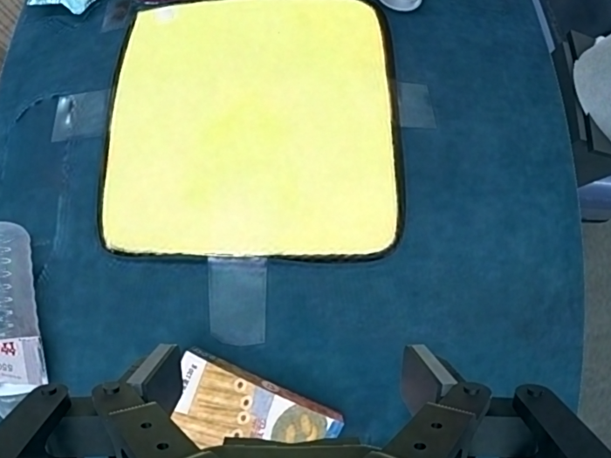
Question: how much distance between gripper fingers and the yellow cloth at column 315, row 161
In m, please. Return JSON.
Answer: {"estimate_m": 0.242}

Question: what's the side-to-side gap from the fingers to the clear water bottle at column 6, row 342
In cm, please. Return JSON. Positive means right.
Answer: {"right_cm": -26.5}

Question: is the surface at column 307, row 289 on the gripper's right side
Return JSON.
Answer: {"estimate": true}

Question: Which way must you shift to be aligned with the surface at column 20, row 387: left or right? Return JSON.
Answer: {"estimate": "left"}

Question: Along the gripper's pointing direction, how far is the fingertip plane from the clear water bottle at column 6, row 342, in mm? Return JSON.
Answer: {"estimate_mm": 134}

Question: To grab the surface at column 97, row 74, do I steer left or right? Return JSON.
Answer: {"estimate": "left"}

